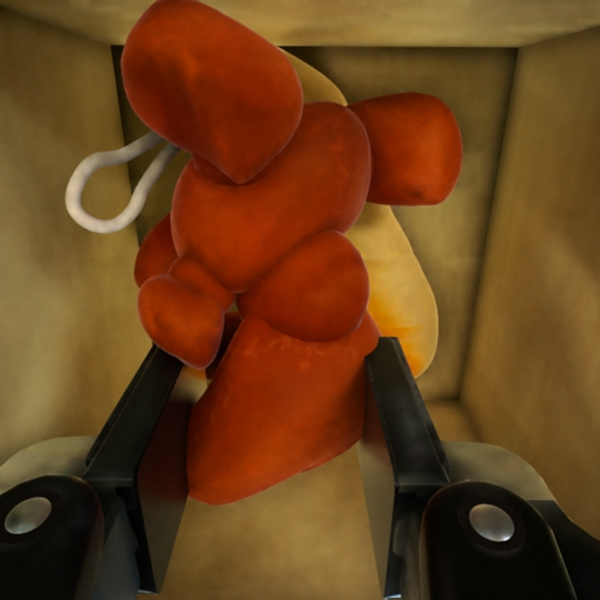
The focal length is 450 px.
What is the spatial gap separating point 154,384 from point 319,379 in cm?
2.5

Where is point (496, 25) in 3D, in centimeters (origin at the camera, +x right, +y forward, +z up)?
(3.7, 8.6, 5.2)

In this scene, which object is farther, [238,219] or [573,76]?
[573,76]

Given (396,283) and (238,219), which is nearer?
(238,219)

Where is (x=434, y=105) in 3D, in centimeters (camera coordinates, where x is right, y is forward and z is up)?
(2.3, 7.9, 3.4)

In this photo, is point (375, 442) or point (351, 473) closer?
point (375, 442)

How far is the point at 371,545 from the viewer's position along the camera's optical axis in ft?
0.347

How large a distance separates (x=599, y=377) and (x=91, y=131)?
4.69 inches

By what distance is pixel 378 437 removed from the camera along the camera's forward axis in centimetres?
6.2

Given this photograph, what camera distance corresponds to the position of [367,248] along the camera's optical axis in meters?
0.113

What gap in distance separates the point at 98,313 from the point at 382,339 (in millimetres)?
68

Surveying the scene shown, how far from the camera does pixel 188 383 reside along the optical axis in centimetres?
7.6

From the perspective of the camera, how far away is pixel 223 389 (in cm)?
7.3

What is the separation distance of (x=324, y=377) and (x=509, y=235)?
78mm

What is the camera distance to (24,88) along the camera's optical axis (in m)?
0.078

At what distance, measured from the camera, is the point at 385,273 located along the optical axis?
0.117 meters

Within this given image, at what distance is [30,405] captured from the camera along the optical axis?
0.079 meters
